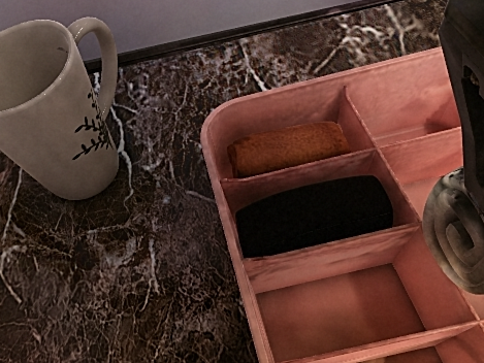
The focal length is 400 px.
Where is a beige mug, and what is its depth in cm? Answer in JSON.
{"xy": [43, 128], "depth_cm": 27.9}
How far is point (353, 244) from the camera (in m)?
0.251
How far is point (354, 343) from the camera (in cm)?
27.3
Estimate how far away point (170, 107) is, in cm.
42.5
